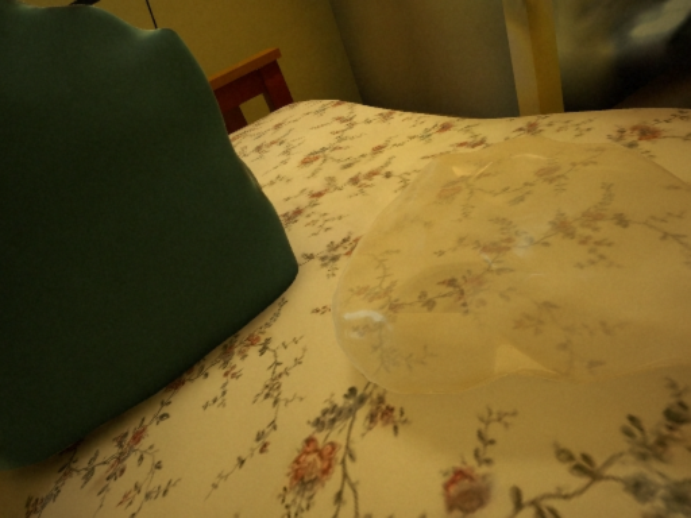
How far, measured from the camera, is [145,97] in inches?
15.17

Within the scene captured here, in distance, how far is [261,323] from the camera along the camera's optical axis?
18.39 inches

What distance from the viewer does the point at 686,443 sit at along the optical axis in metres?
0.24

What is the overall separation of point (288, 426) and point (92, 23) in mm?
338

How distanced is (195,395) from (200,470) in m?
0.08

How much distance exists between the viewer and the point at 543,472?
258 mm

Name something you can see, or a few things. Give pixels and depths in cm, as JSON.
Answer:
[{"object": "clear bag", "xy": [412, 293], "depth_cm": 28.0}]

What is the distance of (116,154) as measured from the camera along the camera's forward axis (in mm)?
384

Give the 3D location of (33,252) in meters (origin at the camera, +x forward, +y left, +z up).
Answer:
(0.382, 0.242, 0.005)

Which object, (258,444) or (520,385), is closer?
(520,385)

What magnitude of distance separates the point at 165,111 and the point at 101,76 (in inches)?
1.98

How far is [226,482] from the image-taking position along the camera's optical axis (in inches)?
13.25

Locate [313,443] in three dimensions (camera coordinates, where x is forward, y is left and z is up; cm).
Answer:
(33.0, 2.1, -12.3)

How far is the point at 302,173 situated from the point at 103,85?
0.39 m

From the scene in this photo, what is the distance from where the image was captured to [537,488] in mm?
252

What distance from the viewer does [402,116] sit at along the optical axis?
812 millimetres

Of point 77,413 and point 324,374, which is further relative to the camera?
point 77,413

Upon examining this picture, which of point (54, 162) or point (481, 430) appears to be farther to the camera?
point (54, 162)
